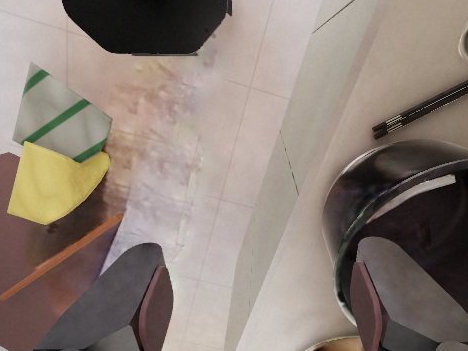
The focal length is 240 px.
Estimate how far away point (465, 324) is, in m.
0.081
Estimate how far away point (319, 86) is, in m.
0.555
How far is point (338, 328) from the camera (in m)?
0.433
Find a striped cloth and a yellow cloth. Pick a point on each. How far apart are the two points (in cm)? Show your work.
Striped cloth: at (72, 116), depth ≈ 96.4 cm
Yellow cloth: at (40, 188), depth ≈ 98.4 cm
Gap in the image plane ≈ 33.2 cm
Depth gap = 98.4 - 96.4 = 2.0 cm
Straight-line distance = sqrt(gap in the image plane^2 + depth gap^2) = sqrt(33.2^2 + 2.0^2) = 33.3 cm
